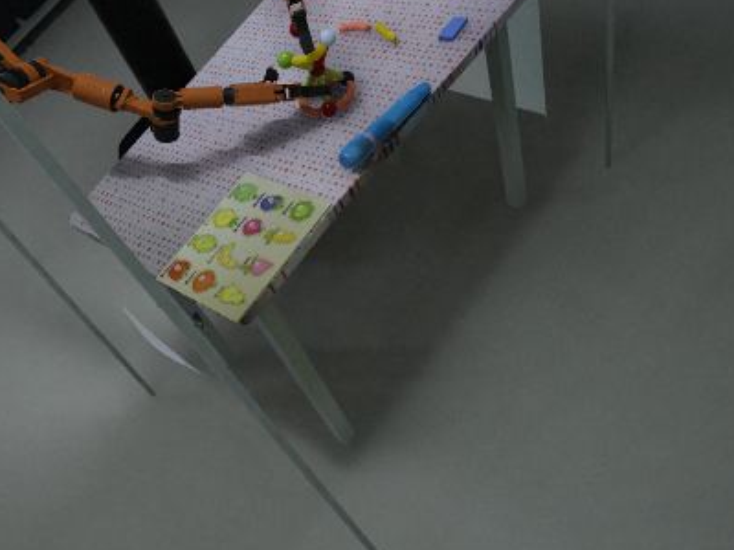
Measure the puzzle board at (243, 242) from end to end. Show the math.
Physical size ≈ 29.7 cm
Endpoints: (196, 301), (287, 187)
Size in the image = √((287 - 196)² + (301 - 187)²) = 146 px
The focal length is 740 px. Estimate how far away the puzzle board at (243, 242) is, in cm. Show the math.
Depth = focal length · physical size / size in the image = 740 · 29.7 / 146 = 150.5 cm
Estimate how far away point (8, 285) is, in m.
2.76
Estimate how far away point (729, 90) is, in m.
2.13
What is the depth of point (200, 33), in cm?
326.0
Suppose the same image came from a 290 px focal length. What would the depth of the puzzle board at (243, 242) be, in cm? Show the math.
Depth = focal length · physical size / size in the image = 290 · 29.7 / 146 = 59.0 cm
